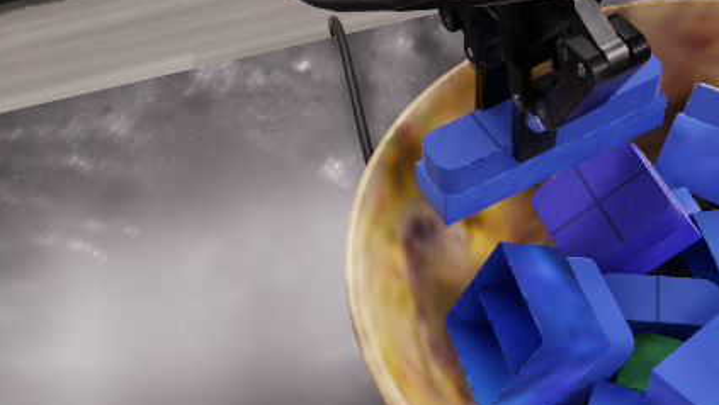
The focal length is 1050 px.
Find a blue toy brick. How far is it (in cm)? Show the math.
Position in the image: (517, 320)
Edges: (459, 358), (613, 296)
Size in the image = √((613 − 459)² + (358 − 296)²) = 166 px
Physical size ≈ 8.3 cm
Distance = focal length × physical size / size in the image = 1050 × 8.3 / 166 = 52.5 cm
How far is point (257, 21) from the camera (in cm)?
226.5
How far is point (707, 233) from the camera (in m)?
0.553
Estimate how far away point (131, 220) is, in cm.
67.3
